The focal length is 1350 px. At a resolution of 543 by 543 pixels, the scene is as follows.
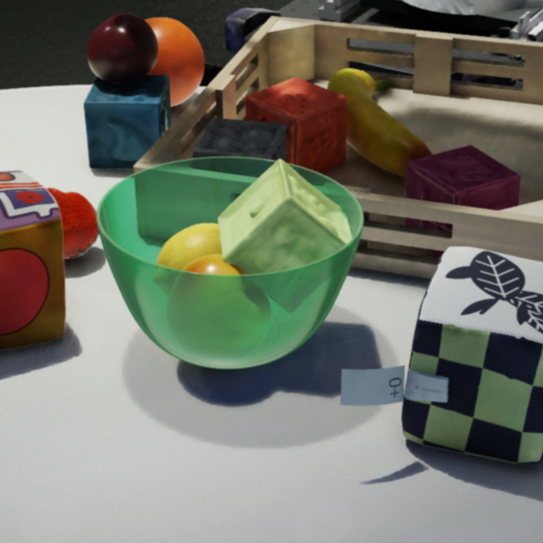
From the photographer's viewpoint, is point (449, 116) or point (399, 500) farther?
point (449, 116)

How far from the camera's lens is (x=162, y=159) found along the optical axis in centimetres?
89.8

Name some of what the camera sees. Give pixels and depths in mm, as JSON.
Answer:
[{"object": "dark red plum", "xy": [130, 57], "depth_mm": 983}, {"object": "patterned toy block", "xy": [482, 318], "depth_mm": 676}, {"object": "green bowl", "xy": [256, 319], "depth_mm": 723}]

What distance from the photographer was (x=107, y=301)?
0.842 metres

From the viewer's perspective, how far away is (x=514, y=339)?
0.664m

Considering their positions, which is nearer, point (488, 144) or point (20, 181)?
point (20, 181)

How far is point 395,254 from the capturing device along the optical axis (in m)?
0.865

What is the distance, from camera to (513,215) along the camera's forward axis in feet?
2.705

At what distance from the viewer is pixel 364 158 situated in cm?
100.8

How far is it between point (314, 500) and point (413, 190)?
0.914ft

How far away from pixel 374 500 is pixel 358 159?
384 mm

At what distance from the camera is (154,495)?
26.83 inches

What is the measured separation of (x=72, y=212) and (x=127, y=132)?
0.141 m

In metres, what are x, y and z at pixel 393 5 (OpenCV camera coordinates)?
(0.119, -0.258, 1.308)

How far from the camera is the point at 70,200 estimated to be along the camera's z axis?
862 millimetres

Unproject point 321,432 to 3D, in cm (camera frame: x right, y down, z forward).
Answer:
(2.7, 8.7, 72.5)

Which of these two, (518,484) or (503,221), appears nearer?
(518,484)

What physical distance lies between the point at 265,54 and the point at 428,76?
13.4cm
